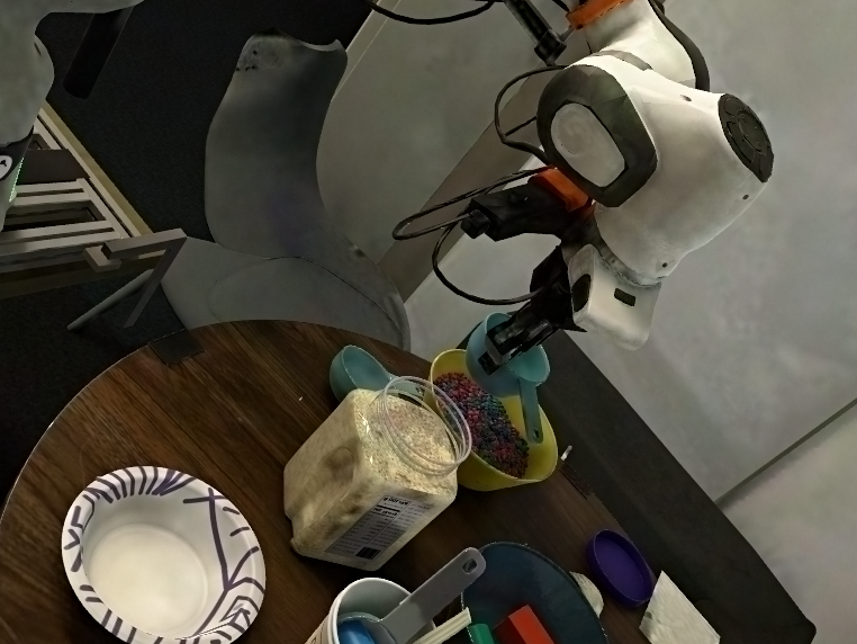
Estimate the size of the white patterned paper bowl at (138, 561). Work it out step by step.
Actual size ≈ 14.9 cm
Edge pixels: (74, 501), (253, 621)
Apparent size = √((253 − 74)² + (621 − 501)²) = 216 px
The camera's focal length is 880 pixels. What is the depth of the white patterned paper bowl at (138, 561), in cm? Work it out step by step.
Distance = focal length × actual size ÷ apparent size = 880 × 14.9 ÷ 216 = 60.7 cm
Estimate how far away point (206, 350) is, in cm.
83.3
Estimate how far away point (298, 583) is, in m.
0.725
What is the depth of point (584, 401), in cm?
198.0
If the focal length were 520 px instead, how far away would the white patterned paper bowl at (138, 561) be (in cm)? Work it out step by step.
Distance = focal length × actual size ÷ apparent size = 520 × 14.9 ÷ 216 = 35.9 cm
